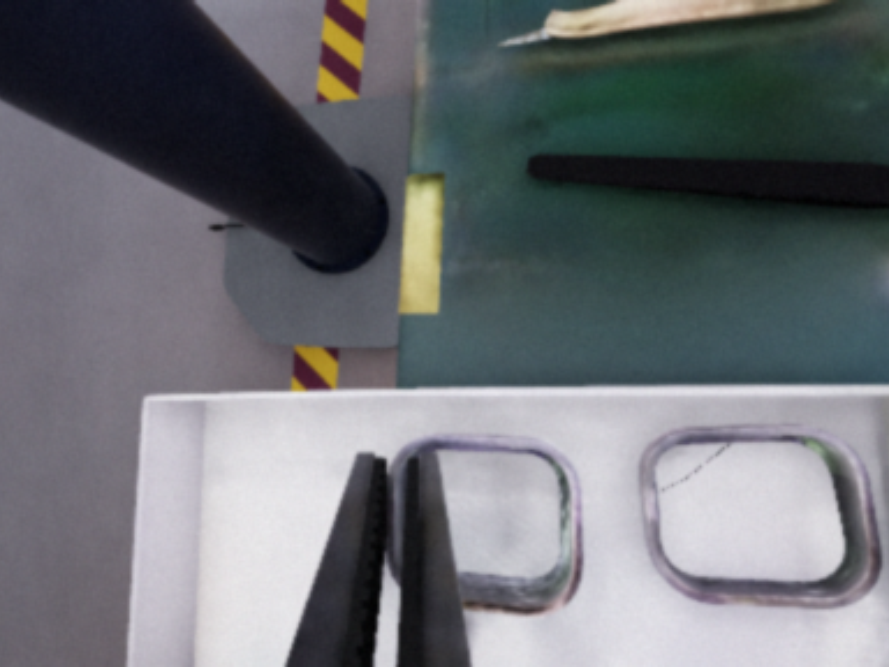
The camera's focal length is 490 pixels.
Q1. Is it a move to the right to line the TCP up with the black tweezers?
A1. Yes

Q2. Moving forward 6 centimeters along where it's aimed, does the hand stay short of the black tweezers?
A2. No

Q3. In the wrist camera, up or down from the end effector centerline, how far is the black tweezers (cm)? Reply in plain English.
A3. 7.3 centimeters up.

